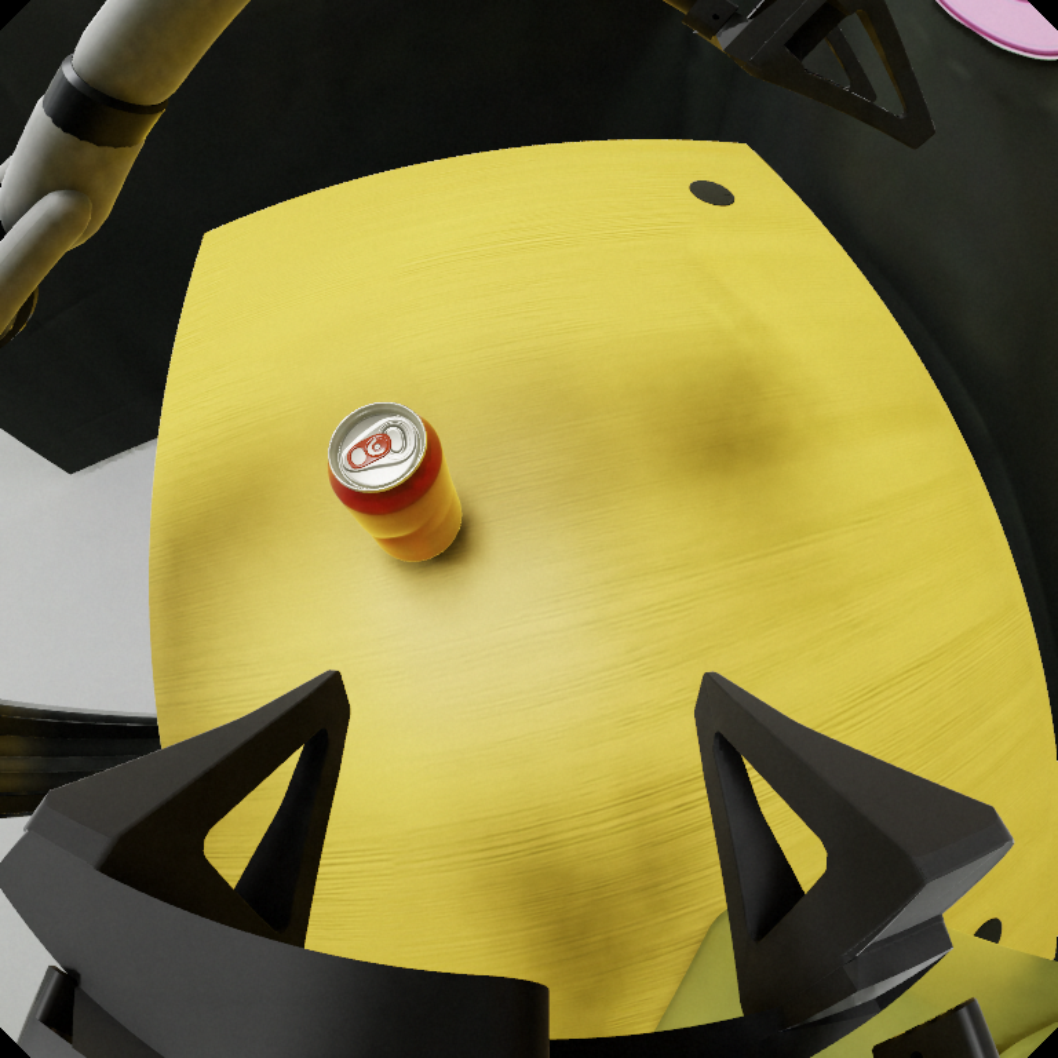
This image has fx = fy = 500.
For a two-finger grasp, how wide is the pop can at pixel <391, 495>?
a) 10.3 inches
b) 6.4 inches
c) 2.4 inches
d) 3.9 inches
c
